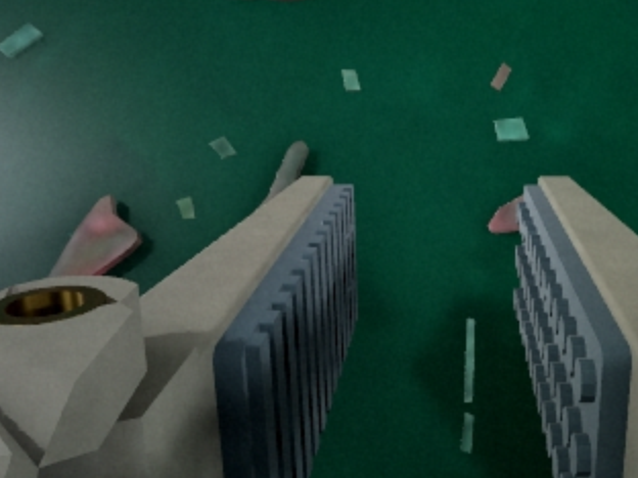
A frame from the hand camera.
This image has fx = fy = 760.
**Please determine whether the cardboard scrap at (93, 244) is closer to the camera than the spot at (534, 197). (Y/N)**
N

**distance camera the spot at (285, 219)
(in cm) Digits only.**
8.2

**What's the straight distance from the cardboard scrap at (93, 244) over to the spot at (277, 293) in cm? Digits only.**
7.9

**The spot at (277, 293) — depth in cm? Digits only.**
6.2

